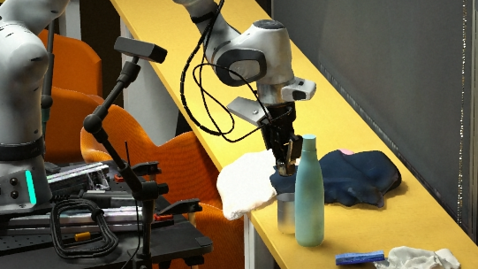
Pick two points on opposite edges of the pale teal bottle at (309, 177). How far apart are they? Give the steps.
Actual size ≈ 26.7 cm
Edge pixels: (309, 134), (309, 246)
Size in pixels = 246 - 134 = 112 px
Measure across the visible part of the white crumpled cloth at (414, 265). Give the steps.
Actual size ≈ 19.8 cm
Edge pixels: (374, 265), (460, 265)
Size in pixels = 460 - 374 = 86 px
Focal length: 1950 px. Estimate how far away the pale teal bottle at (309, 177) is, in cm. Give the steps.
Depth = focal length × actual size / size in pixels = 1950 × 26.7 / 112 = 464.9 cm
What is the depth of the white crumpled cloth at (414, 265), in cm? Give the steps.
Depth = focal length × actual size / size in pixels = 1950 × 19.8 / 86 = 449.0 cm
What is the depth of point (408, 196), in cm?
482.9
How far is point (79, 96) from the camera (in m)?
6.098
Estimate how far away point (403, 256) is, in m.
4.350
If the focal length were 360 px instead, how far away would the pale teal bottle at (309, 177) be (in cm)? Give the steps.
Depth = focal length × actual size / size in pixels = 360 × 26.7 / 112 = 85.8 cm
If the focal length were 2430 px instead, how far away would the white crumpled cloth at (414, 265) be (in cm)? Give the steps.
Depth = focal length × actual size / size in pixels = 2430 × 19.8 / 86 = 559.5 cm
